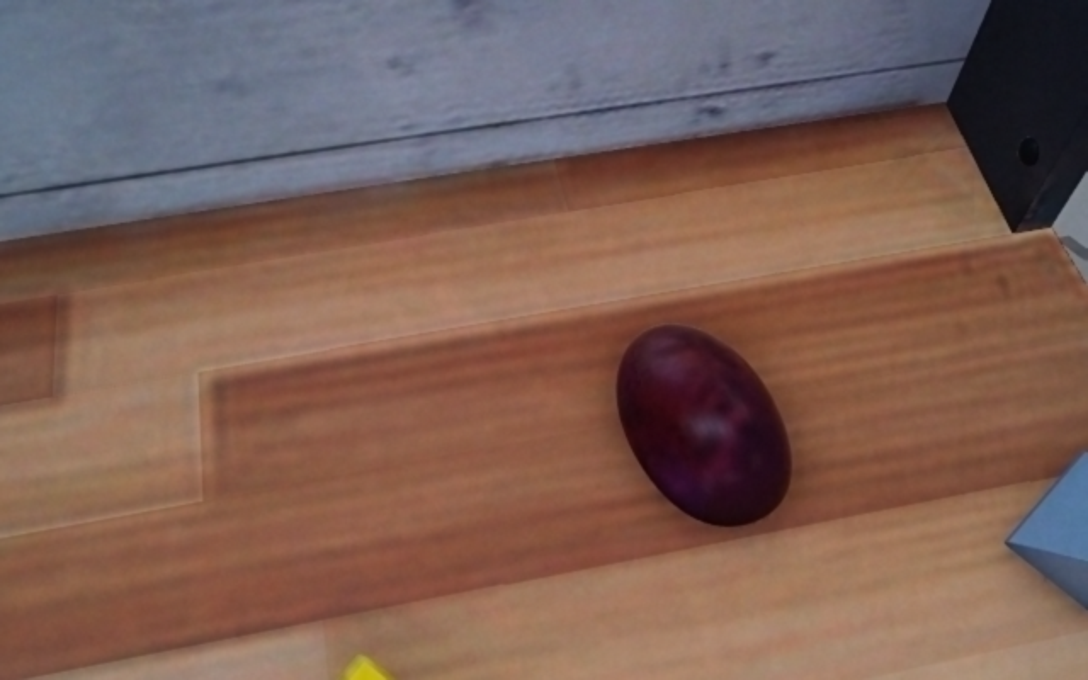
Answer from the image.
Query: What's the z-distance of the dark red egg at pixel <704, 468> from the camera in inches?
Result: 8.3
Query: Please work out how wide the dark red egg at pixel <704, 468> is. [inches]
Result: 1.2
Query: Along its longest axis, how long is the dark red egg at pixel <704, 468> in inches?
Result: 1.8
